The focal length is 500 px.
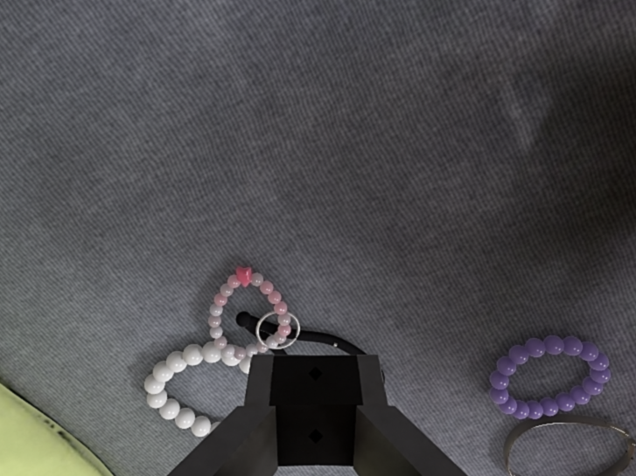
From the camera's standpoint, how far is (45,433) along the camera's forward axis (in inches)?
11.41

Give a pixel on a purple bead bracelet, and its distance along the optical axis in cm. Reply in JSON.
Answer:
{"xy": [515, 408], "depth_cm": 27.3}

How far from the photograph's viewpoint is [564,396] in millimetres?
278

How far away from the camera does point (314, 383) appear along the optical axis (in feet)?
0.346

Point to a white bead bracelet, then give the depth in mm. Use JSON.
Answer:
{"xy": [158, 392], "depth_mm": 273}

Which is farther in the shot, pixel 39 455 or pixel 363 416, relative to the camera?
pixel 39 455

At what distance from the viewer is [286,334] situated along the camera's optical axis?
0.250m

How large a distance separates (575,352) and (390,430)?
200 millimetres

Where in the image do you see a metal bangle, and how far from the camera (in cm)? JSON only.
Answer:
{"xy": [590, 421], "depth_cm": 28.4}

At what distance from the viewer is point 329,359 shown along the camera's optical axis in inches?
4.42

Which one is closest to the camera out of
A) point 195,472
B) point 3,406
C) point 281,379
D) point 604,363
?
point 195,472

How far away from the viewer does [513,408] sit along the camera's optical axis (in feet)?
0.892

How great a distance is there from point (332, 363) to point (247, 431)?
0.025 meters

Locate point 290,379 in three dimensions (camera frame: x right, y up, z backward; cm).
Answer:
(-0.6, -3.0, -10.6)

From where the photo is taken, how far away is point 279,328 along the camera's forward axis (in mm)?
250

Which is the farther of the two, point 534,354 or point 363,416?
point 534,354

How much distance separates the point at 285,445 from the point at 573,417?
242 mm

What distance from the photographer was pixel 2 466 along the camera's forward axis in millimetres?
280

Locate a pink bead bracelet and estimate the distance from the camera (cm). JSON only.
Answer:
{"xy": [268, 286], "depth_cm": 24.2}

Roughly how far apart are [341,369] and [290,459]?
0.072 ft

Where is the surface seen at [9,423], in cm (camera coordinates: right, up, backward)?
(-17.3, -10.5, -28.0)
